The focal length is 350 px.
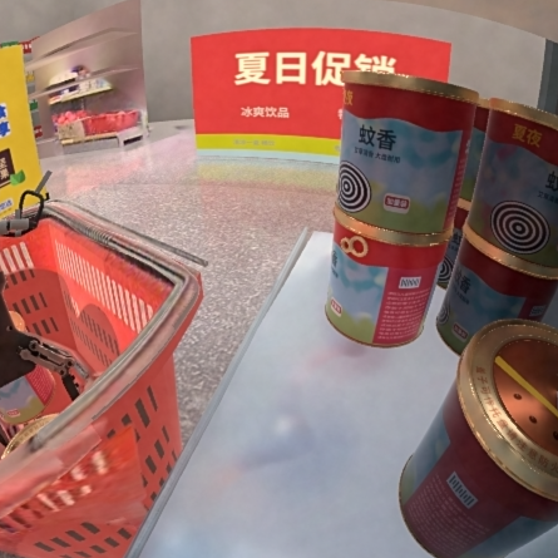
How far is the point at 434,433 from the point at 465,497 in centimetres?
5.1

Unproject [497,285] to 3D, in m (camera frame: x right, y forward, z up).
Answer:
(0.224, 0.310, 0.000)

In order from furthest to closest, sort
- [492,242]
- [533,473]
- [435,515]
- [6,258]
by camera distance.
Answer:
[6,258]
[492,242]
[435,515]
[533,473]

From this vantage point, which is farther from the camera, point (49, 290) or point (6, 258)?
point (49, 290)

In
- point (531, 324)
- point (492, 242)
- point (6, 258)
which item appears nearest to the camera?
point (531, 324)

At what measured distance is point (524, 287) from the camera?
29.3cm

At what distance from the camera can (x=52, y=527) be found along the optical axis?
0.634ft

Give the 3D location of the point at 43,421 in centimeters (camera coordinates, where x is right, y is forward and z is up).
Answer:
(-26.3, 30.0, -14.8)

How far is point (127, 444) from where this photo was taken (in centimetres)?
25.1

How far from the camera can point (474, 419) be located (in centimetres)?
14.5

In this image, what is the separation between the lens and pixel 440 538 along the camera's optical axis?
0.571 feet

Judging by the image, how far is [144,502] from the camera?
287 mm

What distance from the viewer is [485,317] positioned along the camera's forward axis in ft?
1.087

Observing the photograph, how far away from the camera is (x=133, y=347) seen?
0.695 ft

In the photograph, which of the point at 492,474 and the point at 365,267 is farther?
the point at 365,267

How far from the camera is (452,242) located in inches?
18.16

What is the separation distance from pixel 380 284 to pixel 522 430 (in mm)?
225

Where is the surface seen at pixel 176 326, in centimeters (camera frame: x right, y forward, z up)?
(-7.3, 23.7, -3.2)

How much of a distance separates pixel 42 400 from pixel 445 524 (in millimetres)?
593

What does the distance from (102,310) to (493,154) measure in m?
0.490

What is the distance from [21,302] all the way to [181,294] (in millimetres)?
469

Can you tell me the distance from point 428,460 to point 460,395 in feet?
0.215

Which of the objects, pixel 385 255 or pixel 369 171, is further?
pixel 385 255
